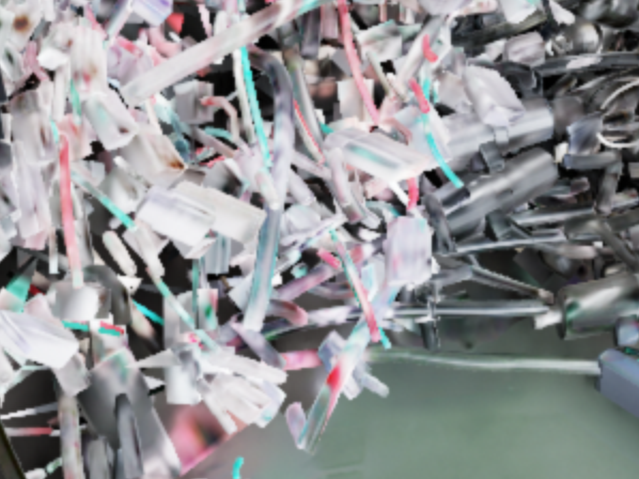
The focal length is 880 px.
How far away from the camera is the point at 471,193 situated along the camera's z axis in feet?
1.126

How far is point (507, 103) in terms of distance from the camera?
31.9 cm

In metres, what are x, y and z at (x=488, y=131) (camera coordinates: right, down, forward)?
(0.067, -0.043, 0.347)

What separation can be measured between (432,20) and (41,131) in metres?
0.144

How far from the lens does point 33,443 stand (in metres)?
0.352

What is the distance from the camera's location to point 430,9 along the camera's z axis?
1.004 feet

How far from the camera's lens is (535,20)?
38.1 cm

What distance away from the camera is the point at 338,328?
0.378 m

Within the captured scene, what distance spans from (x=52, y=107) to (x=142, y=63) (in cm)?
3.6

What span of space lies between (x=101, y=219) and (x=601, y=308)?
0.195 meters

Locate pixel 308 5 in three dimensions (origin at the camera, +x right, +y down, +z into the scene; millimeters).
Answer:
(-3, -77, 286)

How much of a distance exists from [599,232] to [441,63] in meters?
0.093

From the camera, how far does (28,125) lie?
276 millimetres

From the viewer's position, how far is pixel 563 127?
14.20 inches

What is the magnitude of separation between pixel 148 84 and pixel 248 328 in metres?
0.089

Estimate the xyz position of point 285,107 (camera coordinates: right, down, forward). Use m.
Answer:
(-0.012, -0.045, 0.298)

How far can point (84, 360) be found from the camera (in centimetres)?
31.7

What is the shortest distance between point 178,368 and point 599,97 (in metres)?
0.214
